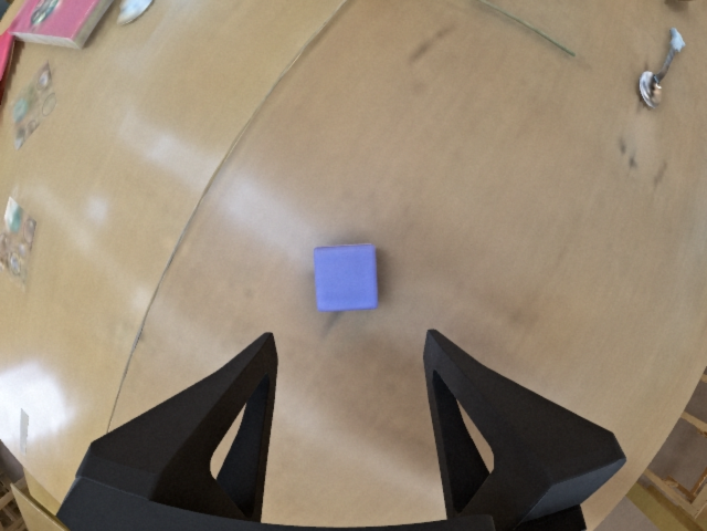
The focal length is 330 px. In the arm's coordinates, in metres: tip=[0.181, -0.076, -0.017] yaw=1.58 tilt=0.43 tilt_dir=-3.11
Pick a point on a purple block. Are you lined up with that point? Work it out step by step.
Purple block: pixel (351, 281)
Spot straight below the gripper: (350, 308)
Error right in the image ≈ 0.001 m
Error up in the image ≈ 0.018 m
Image right, in the arm's axes = (cos(yaw), sin(yaw)) = (cos(1.58), sin(1.58)) = (-0.009, 1.000)
Image up, in the arm's axes = (-sin(yaw), cos(yaw)) = (-1.000, -0.009)
Move = error right * image right + error up * image up = 0.001 * (-0.009, 1.000) + 0.018 * (-1.000, -0.009) = (-0.018, 0.001) m
Target = tip + move = (0.181, -0.076) + (-0.018, 0.001) = (0.163, -0.075) m
Distance to move = sqrt((-0.018)^2 + 0.001^2) = 0.018 m
Lined up (within 0.02 m)? 0.018 < 0.02, so yes
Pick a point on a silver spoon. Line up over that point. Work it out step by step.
Silver spoon: pixel (652, 89)
Spot straight below the gripper: (350, 308)
Error right in the image ≈ 0.251 m
Error up in the image ≈ 0.165 m
Image right, in the arm's axes = (cos(yaw), sin(yaw)) = (cos(1.58), sin(1.58)) = (-0.009, 1.000)
Image up, in the arm's axes = (-sin(yaw), cos(yaw)) = (-1.000, -0.009)
Move = error right * image right + error up * image up = 0.251 * (-0.009, 1.000) + 0.165 * (-1.000, -0.009) = (-0.167, 0.250) m
Target = tip + move = (0.181, -0.076) + (-0.167, 0.250) = (0.014, 0.174) m
Distance to move = sqrt((-0.167)^2 + 0.250^2) = 0.301 m
Lined up before the move (within 0.02 m)? 0.301 >= 0.02, so no
